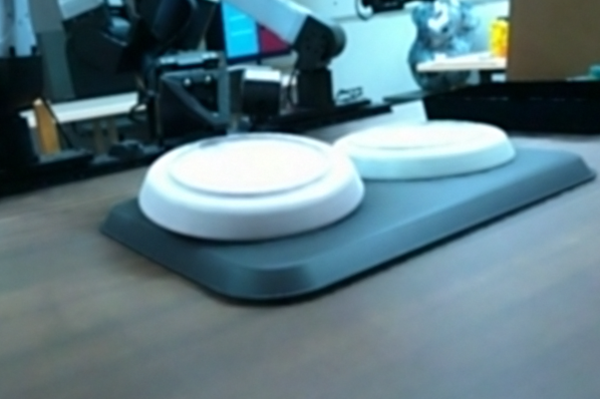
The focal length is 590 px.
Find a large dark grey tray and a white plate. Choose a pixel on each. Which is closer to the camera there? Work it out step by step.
Large dark grey tray: at (317, 258), depth ≈ 37.5 cm
White plate: at (198, 181), depth ≈ 46.0 cm
Depths: 37.5 < 46.0
Closer to the camera: large dark grey tray
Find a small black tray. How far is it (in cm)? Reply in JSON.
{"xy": [506, 107], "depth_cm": 76.3}
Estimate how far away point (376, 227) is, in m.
0.42
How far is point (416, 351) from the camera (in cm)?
28.9
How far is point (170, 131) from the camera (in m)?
0.60
